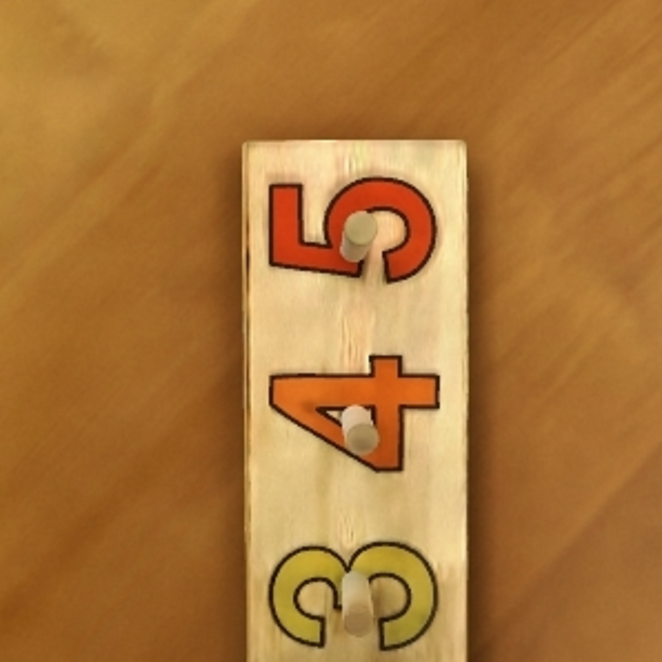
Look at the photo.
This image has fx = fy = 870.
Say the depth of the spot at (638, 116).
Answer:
Maybe 22.1 cm.
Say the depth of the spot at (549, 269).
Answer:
Maybe 22.3 cm.
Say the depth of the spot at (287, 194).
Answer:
Maybe 21.1 cm.
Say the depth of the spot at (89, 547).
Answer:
Maybe 22.8 cm.
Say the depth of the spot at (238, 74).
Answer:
Maybe 22.3 cm.
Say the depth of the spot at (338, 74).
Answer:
Maybe 22.2 cm.
